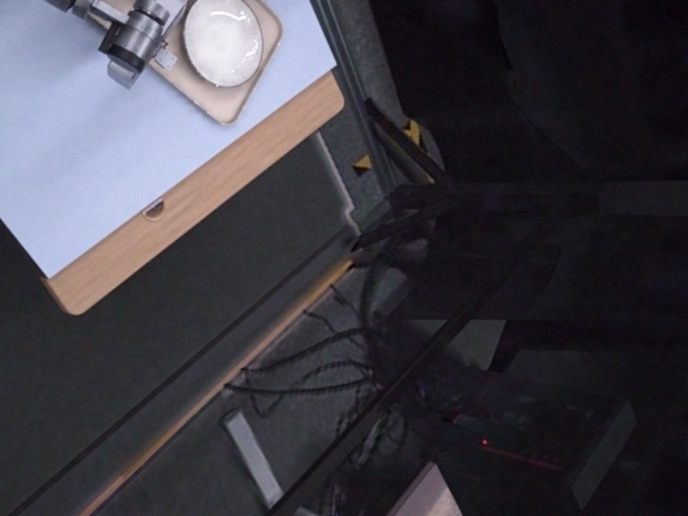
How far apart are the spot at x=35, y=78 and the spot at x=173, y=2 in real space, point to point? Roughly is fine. Best guess: 1 ft.
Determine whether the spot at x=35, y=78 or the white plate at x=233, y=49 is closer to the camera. I'd say the spot at x=35, y=78.
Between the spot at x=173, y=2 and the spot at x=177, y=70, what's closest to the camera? That would be the spot at x=173, y=2.
